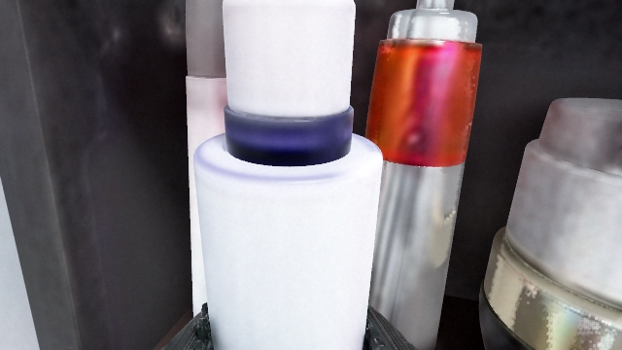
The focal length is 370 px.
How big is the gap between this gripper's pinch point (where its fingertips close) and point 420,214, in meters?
0.056

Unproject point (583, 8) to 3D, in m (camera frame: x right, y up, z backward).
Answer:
(0.104, 0.064, -0.140)

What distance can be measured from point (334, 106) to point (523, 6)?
128mm

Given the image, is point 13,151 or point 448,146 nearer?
point 13,151

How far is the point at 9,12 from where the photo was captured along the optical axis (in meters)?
0.082

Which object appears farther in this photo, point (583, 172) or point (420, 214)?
point (420, 214)

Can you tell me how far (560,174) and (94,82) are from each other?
0.441 ft

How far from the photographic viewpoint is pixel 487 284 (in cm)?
13.2

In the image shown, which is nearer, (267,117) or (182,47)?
(267,117)

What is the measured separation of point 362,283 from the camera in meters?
0.071

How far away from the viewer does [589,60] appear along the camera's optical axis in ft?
0.473

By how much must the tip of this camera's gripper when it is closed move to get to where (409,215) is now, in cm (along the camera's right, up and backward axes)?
(3.9, 2.5, -2.6)

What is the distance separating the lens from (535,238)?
0.370 feet

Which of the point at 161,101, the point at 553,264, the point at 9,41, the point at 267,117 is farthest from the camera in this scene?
the point at 161,101

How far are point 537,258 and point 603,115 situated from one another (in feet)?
0.147

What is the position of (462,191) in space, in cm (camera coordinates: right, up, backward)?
(7.0, -0.7, -17.1)

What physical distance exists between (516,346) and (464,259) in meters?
0.069

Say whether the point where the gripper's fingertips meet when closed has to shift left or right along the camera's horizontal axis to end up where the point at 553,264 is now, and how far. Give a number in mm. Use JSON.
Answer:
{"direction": "right", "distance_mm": 77}

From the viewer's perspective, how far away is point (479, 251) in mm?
177

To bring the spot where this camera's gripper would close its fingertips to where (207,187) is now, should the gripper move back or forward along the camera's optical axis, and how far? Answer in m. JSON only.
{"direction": "back", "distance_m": 0.036}

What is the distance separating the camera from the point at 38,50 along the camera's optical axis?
0.087m

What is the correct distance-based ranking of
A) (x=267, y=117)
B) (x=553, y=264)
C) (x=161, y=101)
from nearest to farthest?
1. (x=267, y=117)
2. (x=553, y=264)
3. (x=161, y=101)

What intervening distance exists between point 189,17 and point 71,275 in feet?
0.262

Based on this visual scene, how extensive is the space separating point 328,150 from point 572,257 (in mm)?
85

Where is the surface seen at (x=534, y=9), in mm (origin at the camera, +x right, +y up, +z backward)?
(87, 65, -144)

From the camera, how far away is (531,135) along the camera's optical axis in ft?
0.515

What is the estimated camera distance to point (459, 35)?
0.359 ft
